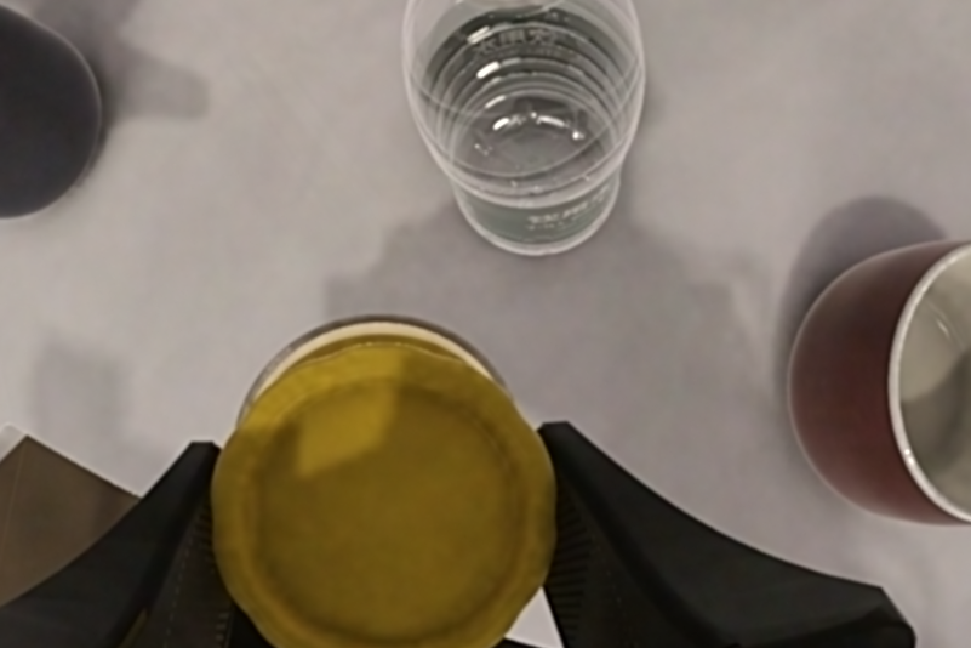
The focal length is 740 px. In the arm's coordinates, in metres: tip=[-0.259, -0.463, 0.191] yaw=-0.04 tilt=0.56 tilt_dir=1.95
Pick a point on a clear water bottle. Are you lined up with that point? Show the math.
Clear water bottle: pixel (491, 87)
Where the gripper would land: (475, 428)
Error right in the picture ~ 0.023 m
Error up in the picture ~ 0.071 m
Picture right, in the arm's axes = (cos(yaw), sin(yaw)) = (cos(-0.04), sin(-0.04)) = (0.999, -0.040)
Picture up, in the arm's axes = (-sin(yaw), cos(yaw)) = (0.040, 0.999)
Move = error right * picture right + error up * picture up = 0.023 * (0.999, -0.040) + 0.071 * (0.040, 0.999) = (0.026, 0.070) m
Target = tip + move = (-0.259, -0.463) + (0.026, 0.070) = (-0.233, -0.393) m
Distance to move = sqrt(0.026**2 + 0.070**2) = 0.075 m
Lined up (within 0.02 m)? 0.075 >= 0.02, so no
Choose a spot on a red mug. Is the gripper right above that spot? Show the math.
Red mug: pixel (937, 328)
Where the gripper would land: (475, 428)
Error right in the picture ~ 0.184 m
Error up in the picture ~ 0.023 m
Picture right, in the arm's axes = (cos(yaw), sin(yaw)) = (cos(-0.04), sin(-0.04)) = (0.999, -0.040)
Picture up, in the arm's axes = (-sin(yaw), cos(yaw)) = (0.040, 0.999)
Move = error right * picture right + error up * picture up = 0.184 * (0.999, -0.040) + 0.023 * (0.040, 0.999) = (0.185, 0.016) m
Target = tip + move = (-0.259, -0.463) + (0.185, 0.016) = (-0.074, -0.447) m
Distance to move = sqrt(0.185**2 + 0.016**2) = 0.186 m
Lined up (within 0.02 m)? 0.186 >= 0.02, so no
